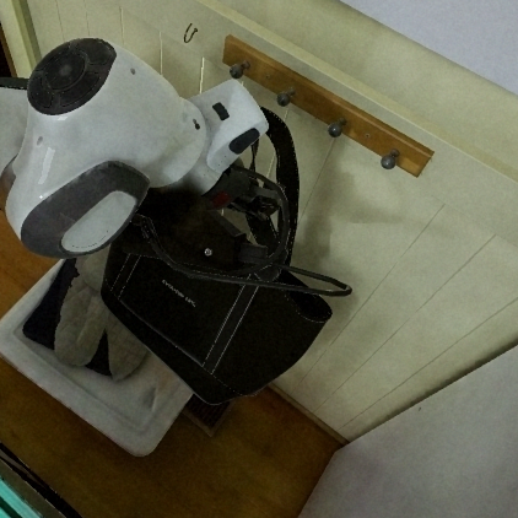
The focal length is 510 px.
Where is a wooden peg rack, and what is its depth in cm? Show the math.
Pixel: (335, 109)
Edge pixels: (224, 47), (425, 164)
Apparent size = sqrt((425 - 224)^2 + (164 - 47)^2) = 233 px
Physical size: about 31.4 cm
Distance from the camera = focal length * physical size / apparent size = 510 * 31.4 / 233 = 68.7 cm
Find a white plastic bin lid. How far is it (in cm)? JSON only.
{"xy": [96, 400], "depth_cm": 140.0}
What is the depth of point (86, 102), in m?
0.35
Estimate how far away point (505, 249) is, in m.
0.69
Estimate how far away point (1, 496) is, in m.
0.71
